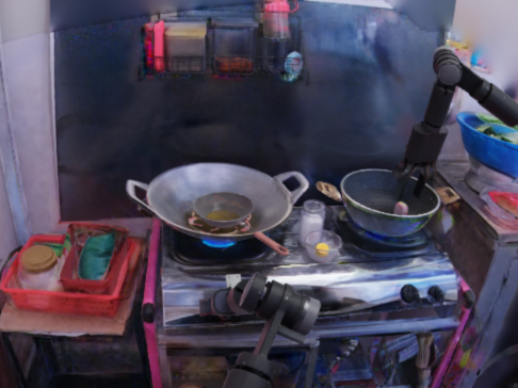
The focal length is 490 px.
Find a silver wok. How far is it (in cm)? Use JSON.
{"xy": [273, 196], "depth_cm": 120.1}
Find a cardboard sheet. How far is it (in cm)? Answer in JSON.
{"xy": [20, 319], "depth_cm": 106.5}
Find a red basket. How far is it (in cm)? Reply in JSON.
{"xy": [104, 310], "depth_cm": 107.0}
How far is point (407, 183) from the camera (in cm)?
126.0
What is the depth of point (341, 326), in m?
1.10
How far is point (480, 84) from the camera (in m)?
0.96
